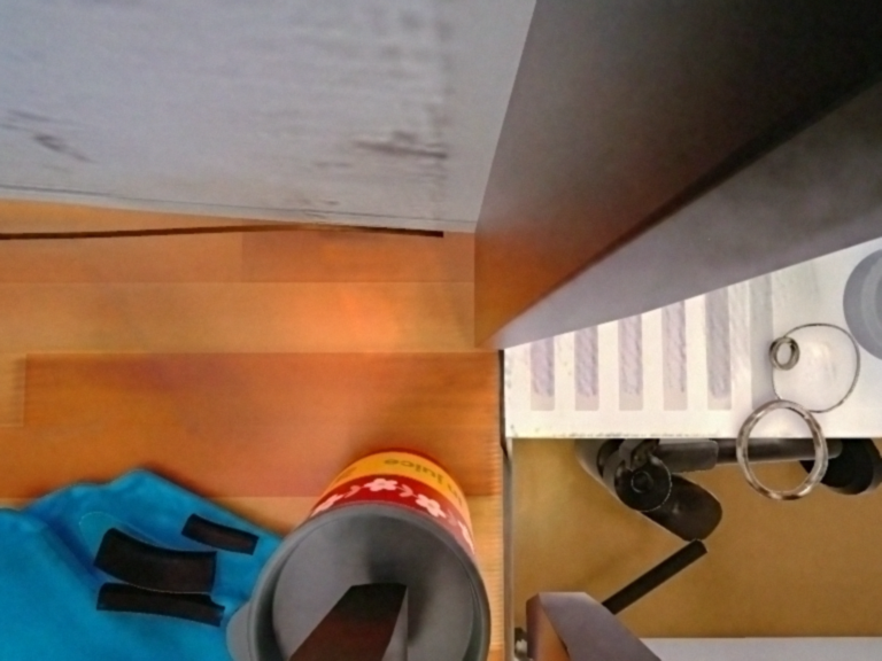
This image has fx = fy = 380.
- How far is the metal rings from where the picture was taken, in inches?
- 6.0 inches
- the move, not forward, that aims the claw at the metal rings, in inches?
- Right by 5.7 inches and up by 0.9 inches
